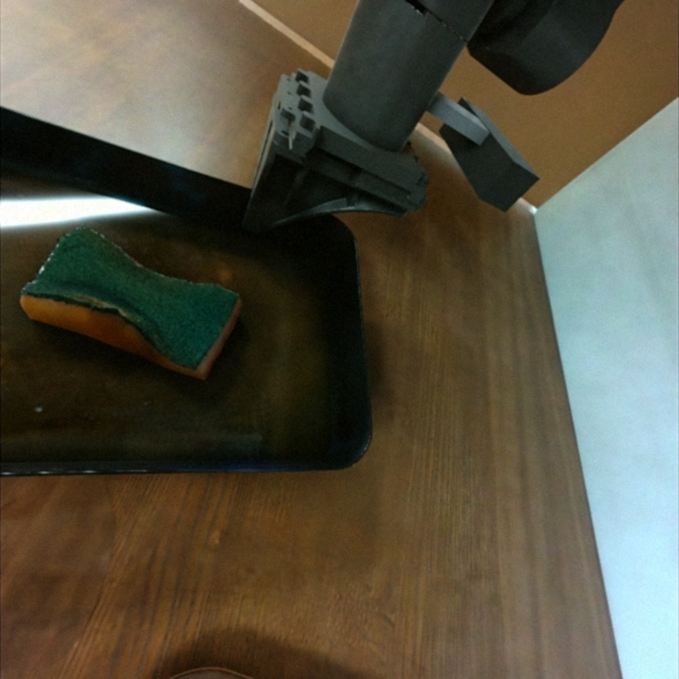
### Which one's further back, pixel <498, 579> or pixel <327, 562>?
pixel <498, 579>

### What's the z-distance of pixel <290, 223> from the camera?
approx. 24.4cm

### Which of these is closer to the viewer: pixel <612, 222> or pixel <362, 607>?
pixel <362, 607>

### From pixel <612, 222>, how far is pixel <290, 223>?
approx. 49.2cm

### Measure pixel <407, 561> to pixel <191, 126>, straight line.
approx. 43.1cm

